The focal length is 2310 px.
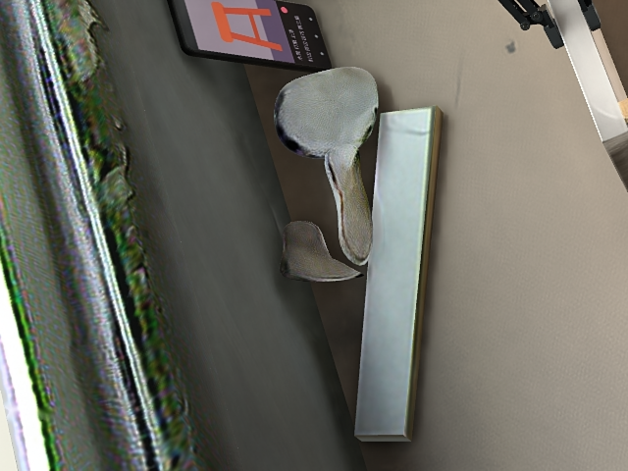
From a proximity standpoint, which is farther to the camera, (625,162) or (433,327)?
(433,327)

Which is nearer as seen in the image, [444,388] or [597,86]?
[597,86]

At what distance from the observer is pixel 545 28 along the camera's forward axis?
167.8 centimetres

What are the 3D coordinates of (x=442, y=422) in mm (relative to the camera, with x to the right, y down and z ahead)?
(104, 152, 1883)

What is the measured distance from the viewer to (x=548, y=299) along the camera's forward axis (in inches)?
74.14

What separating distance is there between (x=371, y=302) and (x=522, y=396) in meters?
0.155

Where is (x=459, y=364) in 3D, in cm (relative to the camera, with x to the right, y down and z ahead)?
(11.9, 10.6, 189.4)

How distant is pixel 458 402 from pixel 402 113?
26.2 centimetres

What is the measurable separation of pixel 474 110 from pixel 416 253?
0.141 metres

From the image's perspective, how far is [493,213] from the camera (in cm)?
193.1

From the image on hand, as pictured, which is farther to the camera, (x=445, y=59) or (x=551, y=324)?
(x=445, y=59)

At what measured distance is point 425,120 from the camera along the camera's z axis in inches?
77.44

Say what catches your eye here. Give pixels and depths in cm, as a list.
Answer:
- long pale grey board (406, 273): 192.2 cm

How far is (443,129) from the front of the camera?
1979 millimetres

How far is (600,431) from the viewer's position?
1.825 m

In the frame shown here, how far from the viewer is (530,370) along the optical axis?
1.867 m

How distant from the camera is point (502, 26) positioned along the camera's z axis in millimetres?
1990

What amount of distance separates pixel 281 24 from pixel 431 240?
0.803 ft
